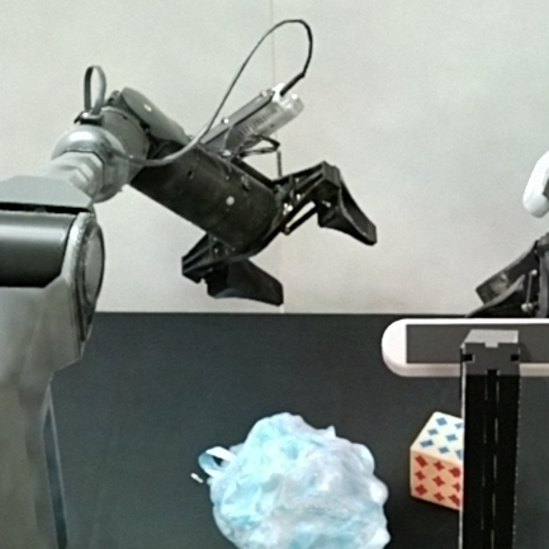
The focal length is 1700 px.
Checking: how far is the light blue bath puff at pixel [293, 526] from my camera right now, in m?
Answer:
About 1.42 m
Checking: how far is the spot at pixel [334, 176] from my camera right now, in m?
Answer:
About 1.34 m
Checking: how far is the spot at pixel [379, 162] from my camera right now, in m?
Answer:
About 1.68 m
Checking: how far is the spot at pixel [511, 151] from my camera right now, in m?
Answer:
About 1.66 m
